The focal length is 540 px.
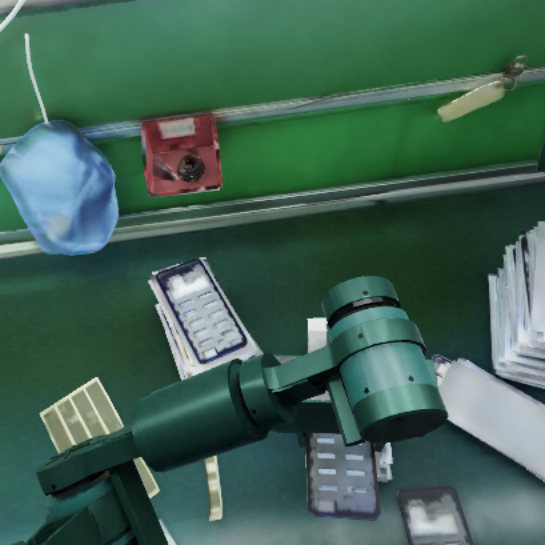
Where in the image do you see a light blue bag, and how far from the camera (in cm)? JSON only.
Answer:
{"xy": [64, 177], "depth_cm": 73.3}

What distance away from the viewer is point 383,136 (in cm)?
93.4

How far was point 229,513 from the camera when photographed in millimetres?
736

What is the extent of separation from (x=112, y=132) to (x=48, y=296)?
323 millimetres

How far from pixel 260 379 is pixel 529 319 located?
21.27 inches

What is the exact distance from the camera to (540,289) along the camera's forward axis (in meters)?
0.774

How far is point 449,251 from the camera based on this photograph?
3.244 ft

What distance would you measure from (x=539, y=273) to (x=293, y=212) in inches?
16.39

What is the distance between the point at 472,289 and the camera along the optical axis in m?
0.943

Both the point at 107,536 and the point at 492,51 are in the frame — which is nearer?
the point at 107,536

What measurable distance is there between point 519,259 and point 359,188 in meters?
0.297

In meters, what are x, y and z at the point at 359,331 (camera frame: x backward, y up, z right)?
(-0.356, -0.035, 0.052)

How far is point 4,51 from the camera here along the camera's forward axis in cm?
65.9

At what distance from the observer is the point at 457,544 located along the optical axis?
72.7 cm

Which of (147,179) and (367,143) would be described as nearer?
(147,179)

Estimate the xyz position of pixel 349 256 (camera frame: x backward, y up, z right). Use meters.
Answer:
(-0.980, 0.032, 0.130)

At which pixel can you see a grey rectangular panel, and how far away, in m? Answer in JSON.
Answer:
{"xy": [197, 312], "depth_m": 0.770}

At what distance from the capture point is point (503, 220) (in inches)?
40.54

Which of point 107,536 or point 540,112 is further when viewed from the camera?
point 540,112
